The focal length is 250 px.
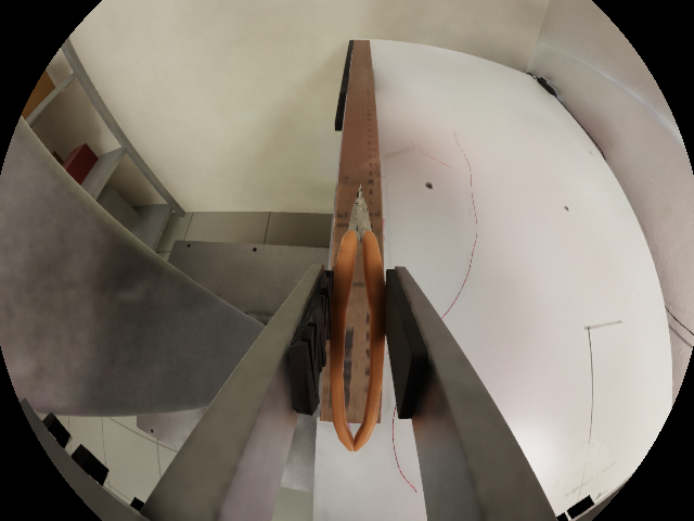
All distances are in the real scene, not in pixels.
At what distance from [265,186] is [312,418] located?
2.790ft

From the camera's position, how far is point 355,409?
0.377 ft

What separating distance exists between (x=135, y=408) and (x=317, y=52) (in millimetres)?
712

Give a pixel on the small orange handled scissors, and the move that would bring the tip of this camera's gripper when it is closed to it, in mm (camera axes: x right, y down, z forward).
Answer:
[368,238], offset (4, -20, 4)

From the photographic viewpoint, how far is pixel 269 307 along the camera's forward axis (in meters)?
0.48

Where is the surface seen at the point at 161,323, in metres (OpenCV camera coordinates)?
(-0.164, 0.056, 0.169)

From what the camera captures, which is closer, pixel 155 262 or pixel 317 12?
pixel 155 262

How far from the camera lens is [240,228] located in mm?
1063

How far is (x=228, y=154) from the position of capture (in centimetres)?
77.3

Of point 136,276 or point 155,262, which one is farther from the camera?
point 155,262

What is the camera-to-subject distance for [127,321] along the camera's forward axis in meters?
0.13

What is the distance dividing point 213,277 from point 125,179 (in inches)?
40.14

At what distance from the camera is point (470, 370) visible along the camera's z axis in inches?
1.29

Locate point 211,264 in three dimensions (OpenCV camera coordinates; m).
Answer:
(-0.320, 0.009, 0.524)

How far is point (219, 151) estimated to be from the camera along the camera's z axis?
0.76 m

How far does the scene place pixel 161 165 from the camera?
80.0 cm

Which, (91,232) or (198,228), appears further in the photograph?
(198,228)

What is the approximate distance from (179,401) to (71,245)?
18.1cm
